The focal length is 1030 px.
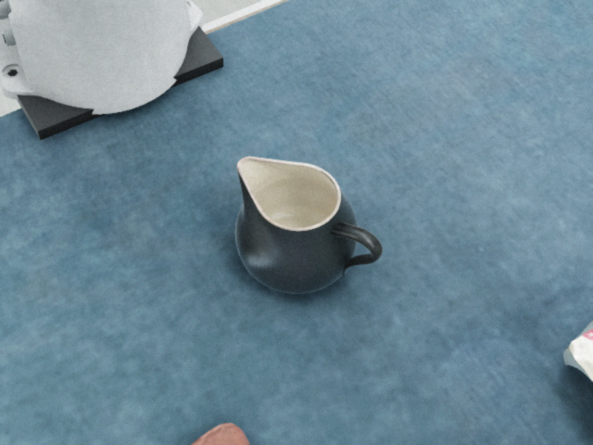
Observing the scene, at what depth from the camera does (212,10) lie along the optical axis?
2.019 m

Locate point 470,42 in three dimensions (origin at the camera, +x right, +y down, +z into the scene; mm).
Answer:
(155, -161, 922)

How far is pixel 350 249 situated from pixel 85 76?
266 millimetres

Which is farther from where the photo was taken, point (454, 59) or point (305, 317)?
point (454, 59)

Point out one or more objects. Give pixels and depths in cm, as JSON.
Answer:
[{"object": "black pitcher", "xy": [306, 210], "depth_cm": 80.2}]

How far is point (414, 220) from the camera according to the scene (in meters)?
0.805

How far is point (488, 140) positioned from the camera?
854 mm

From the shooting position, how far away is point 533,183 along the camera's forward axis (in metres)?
0.828

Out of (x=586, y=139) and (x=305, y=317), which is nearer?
(x=305, y=317)

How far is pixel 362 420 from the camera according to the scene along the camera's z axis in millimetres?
705

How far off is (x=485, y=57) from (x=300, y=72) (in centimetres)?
16.5

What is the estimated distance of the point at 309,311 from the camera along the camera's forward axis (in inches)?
29.73

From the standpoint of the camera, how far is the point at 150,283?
0.768 m

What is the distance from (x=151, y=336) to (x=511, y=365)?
0.258 m

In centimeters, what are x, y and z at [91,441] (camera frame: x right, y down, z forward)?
(-13.8, 14.7, 69.3)

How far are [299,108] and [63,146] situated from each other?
199 millimetres

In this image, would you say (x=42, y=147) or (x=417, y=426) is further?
(x=42, y=147)

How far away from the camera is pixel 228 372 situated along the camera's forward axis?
0.725m
